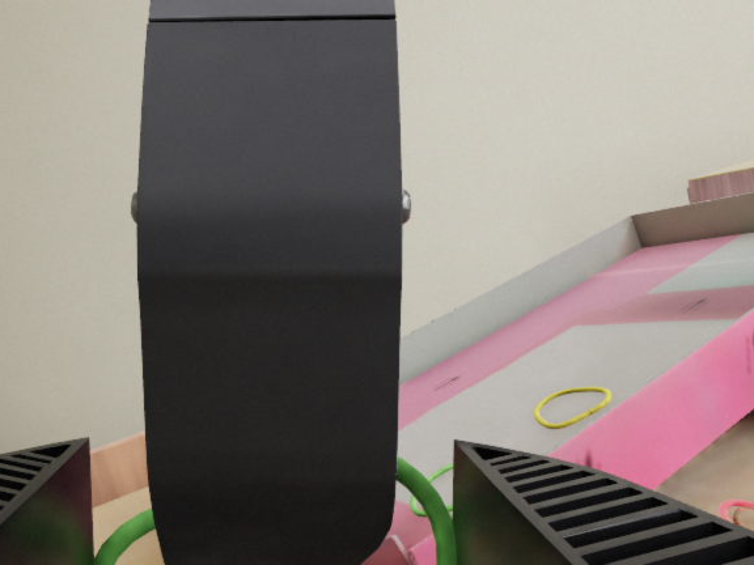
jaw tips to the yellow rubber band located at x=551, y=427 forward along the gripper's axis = 24.7 cm
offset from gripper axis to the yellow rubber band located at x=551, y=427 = 13.3 cm to the right, then 6.0 cm down
